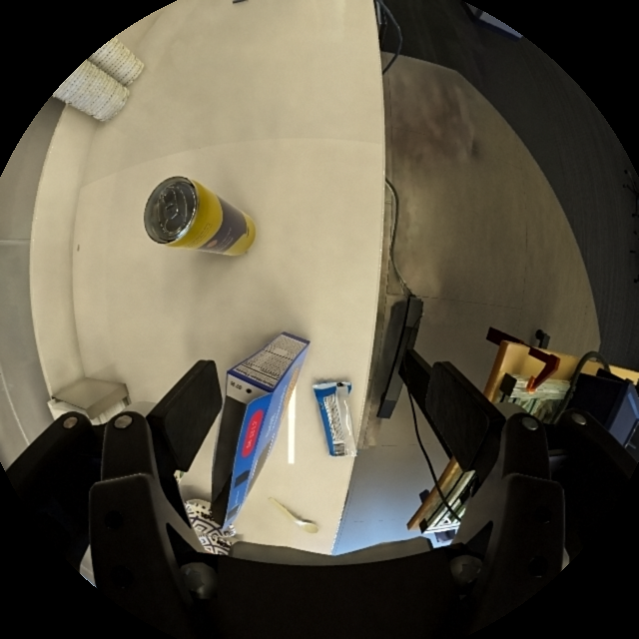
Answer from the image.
does the blue snack box at [266, 383] exceed 200 millimetres in distance from the camera
Answer yes or no.
no
Looking at this photo, is the wrapped snack bar at [340, 433] farther from the camera than the point at [409, 201]? Answer yes or no.
no
Range to the point at [288, 184]? Reply in plain English.
270 millimetres.
